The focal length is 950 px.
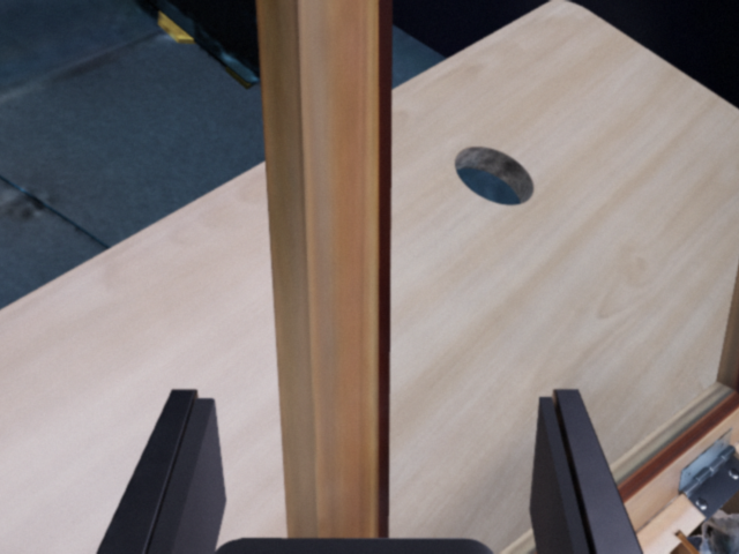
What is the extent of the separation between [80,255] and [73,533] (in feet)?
3.287

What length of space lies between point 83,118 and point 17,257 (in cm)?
30.9

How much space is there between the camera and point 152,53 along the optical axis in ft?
5.354

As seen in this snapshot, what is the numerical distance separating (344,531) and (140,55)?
152.8 cm

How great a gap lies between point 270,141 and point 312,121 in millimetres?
10

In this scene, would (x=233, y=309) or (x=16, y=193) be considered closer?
(x=233, y=309)

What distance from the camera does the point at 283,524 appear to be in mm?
363

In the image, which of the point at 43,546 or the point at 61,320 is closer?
the point at 43,546

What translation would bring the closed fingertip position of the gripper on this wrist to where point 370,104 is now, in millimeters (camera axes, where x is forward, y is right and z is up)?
(5, -1, 59)

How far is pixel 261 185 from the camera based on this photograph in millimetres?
487

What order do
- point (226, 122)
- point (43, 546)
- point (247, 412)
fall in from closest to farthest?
point (43, 546) → point (247, 412) → point (226, 122)

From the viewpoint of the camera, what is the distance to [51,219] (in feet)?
4.319

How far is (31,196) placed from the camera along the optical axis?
1322 millimetres

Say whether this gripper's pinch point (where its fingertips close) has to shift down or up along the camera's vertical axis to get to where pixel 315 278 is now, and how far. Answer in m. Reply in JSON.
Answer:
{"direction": "up", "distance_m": 0.029}

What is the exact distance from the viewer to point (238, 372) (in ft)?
1.326

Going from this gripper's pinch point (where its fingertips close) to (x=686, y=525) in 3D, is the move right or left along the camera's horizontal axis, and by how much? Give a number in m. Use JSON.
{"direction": "right", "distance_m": 0.108}

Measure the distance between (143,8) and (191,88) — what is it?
0.736 ft

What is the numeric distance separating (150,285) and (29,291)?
0.872 meters

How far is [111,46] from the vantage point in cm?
161.0

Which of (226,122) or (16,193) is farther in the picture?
(226,122)

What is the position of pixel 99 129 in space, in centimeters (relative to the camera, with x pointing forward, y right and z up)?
(146.6, -41.3, 22.6)

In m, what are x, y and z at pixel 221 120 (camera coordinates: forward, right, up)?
(1.567, -0.244, 0.257)

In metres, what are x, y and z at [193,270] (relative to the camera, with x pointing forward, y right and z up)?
(0.435, -0.080, 0.003)

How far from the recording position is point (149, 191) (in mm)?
1410

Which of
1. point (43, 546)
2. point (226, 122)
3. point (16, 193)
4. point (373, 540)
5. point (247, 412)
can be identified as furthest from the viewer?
point (226, 122)

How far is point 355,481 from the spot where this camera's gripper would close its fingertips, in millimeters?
41

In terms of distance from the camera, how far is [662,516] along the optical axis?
12.74 inches
